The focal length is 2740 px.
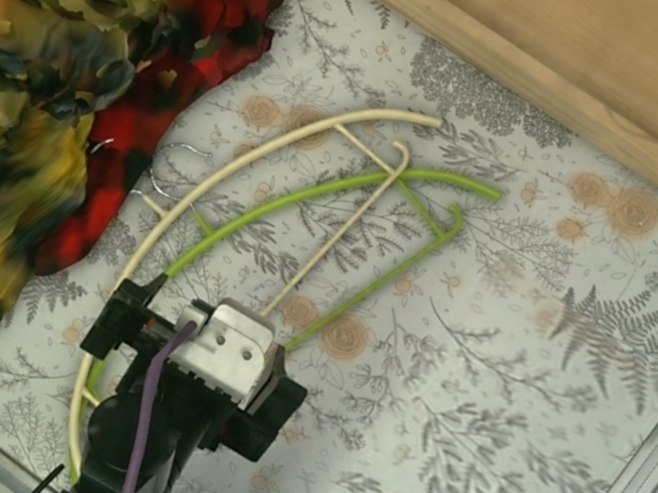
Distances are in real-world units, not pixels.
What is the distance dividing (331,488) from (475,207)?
26.8cm

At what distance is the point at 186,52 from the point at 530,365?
0.387m

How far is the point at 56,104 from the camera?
223.8 centimetres

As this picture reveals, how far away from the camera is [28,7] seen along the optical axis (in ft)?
7.470

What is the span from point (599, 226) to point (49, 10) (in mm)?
493

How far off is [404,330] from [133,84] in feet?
1.000

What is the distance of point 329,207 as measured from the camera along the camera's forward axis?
2.270 metres

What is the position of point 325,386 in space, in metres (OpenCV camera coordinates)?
(-0.003, 0.114, 2.224)

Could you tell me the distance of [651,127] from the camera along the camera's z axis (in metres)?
2.295

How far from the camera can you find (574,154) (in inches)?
90.33

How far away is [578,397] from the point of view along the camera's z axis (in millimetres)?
2231

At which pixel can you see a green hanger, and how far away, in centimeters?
(460, 181), 226.9 centimeters

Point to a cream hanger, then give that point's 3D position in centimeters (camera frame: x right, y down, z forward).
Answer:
[280,142], at (-4.0, -8.6, 226.1)

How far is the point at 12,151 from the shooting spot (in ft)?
7.318

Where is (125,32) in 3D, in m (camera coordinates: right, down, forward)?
(-0.169, -0.178, 2.277)

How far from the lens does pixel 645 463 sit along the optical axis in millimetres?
2237
